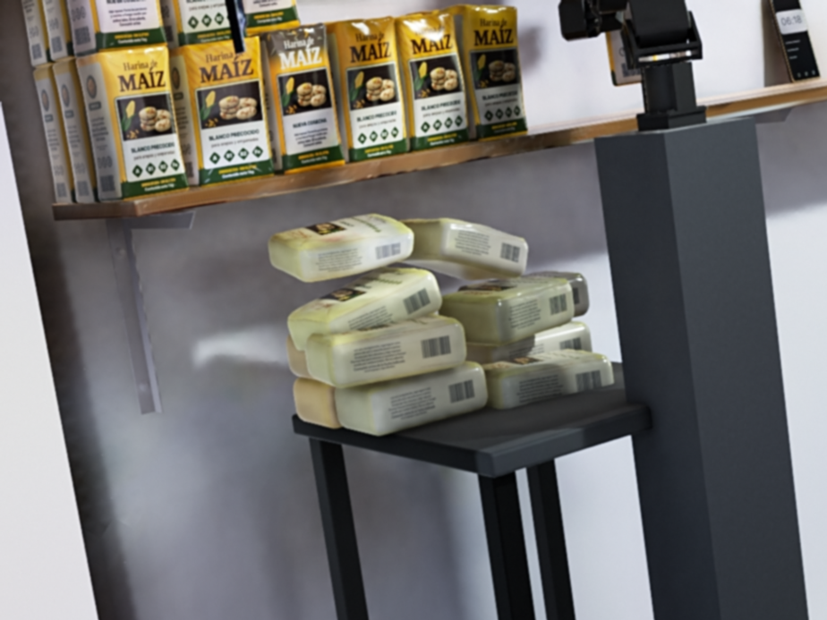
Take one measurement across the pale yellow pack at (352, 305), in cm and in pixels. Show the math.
Real size ≈ 20.4 cm
Endpoints: (288, 324), (436, 281)
Size in pixels = sqrt((436 - 288)^2 + (324 - 281)^2) = 154 px
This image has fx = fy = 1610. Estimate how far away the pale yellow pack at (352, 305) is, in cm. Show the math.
Depth = focal length * real size / size in pixels = 1610 * 20.4 / 154 = 213.3 cm
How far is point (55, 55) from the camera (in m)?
2.075
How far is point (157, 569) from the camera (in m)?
2.324
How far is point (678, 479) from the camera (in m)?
1.984
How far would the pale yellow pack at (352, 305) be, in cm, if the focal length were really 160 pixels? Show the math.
Depth = focal length * real size / size in pixels = 160 * 20.4 / 154 = 21.2 cm
